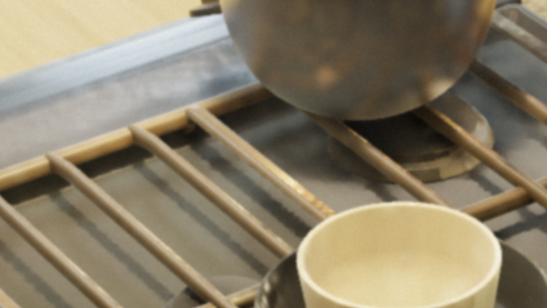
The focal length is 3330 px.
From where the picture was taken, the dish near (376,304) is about 2.0 meters away.
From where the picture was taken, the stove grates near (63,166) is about 2.1 meters away.
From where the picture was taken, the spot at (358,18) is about 2.1 meters away.
